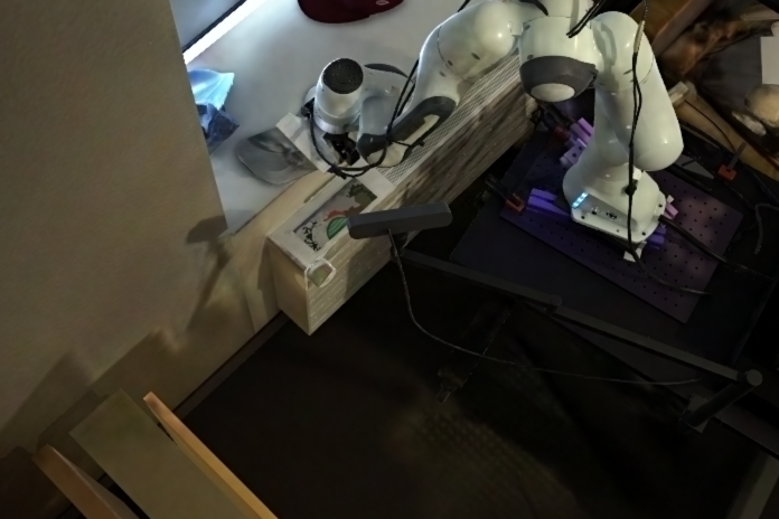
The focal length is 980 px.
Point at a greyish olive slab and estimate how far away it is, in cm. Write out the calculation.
Location: (140, 462)
Edge pixels: (141, 509), (191, 460)
Size in pixels = √((191 − 141)² + (509 − 460)²) = 70 px
True size ≈ 13.0 cm
Depth = focal length × true size ÷ size in pixels = 980 × 13.0 ÷ 70 = 182.0 cm
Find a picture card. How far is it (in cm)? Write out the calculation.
Location: (322, 217)
Edge pixels: (304, 241), (366, 186)
Size in pixels = √((366 − 304)² + (241 − 186)²) = 83 px
True size ≈ 19.7 cm
Depth = focal length × true size ÷ size in pixels = 980 × 19.7 ÷ 83 = 232.6 cm
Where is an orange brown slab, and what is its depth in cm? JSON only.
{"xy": [96, 498], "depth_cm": 186.7}
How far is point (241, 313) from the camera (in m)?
2.46
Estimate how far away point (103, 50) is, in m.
1.30
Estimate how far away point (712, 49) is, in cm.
268.0
